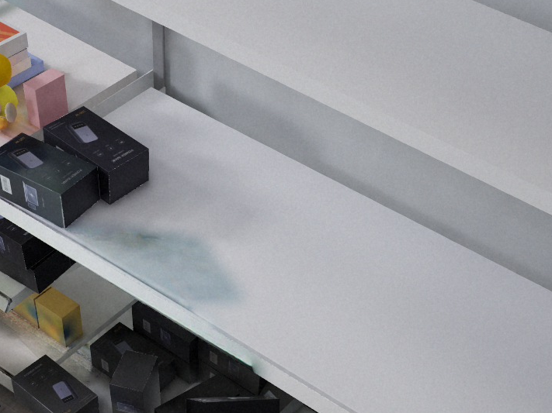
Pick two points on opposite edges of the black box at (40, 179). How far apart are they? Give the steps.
Physical span ≈ 12.7 cm
Edges: (26, 209), (57, 148)
Span in pixels = √((57 − 26)² + (209 − 148)²) = 68 px
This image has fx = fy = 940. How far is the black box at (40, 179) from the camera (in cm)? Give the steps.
Depth = focal length × physical span ÷ span in pixels = 940 × 12.7 ÷ 68 = 175.6 cm
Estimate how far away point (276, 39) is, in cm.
135.0
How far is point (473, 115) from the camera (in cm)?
125.8
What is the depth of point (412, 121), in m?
1.237
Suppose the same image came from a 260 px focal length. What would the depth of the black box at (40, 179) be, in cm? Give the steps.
Depth = focal length × physical span ÷ span in pixels = 260 × 12.7 ÷ 68 = 48.6 cm
